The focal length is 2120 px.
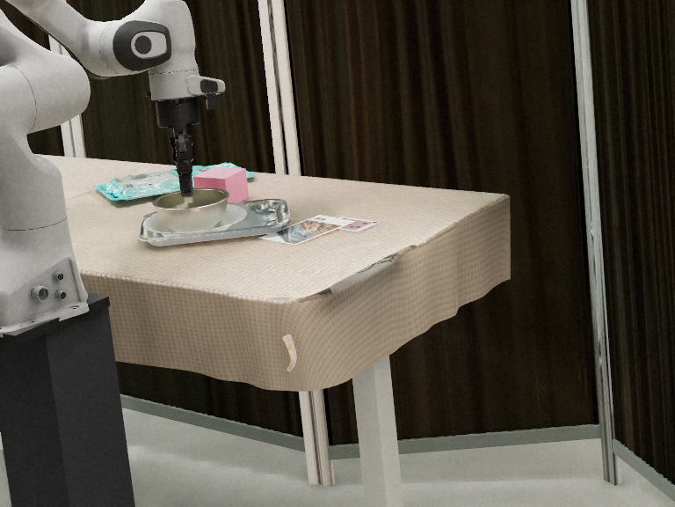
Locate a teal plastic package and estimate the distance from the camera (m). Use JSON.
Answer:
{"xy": [161, 180], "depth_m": 3.992}

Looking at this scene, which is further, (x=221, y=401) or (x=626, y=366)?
(x=221, y=401)

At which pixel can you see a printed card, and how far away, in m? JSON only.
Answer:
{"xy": [305, 229], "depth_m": 3.661}

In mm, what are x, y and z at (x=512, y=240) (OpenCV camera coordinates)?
(352, -26, 4253)

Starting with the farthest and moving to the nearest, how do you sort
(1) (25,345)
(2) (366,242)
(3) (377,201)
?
1. (3) (377,201)
2. (2) (366,242)
3. (1) (25,345)

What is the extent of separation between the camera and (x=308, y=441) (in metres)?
4.47

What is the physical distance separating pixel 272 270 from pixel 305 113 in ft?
2.81

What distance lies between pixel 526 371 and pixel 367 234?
848mm

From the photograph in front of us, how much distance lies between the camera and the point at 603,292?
166.05 inches

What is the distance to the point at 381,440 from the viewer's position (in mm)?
3671

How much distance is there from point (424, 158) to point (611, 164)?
0.39 metres

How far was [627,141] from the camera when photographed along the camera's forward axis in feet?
13.06

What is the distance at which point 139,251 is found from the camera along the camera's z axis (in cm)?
364.3

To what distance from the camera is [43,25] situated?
3677 mm

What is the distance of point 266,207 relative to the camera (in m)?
3.81

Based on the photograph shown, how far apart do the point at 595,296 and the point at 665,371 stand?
0.30 meters

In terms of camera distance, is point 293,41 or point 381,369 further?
point 293,41

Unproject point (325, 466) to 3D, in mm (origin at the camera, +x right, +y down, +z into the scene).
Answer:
(-25, 449, 4467)

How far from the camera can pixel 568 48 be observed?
13.518ft
